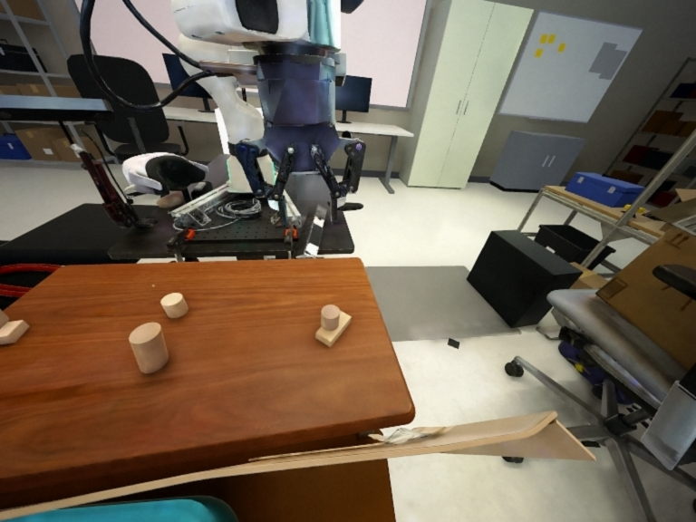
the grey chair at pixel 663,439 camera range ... 52.6 cm
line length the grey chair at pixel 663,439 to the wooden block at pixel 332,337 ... 81.6 cm
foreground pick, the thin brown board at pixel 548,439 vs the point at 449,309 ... The thin brown board at pixel 548,439
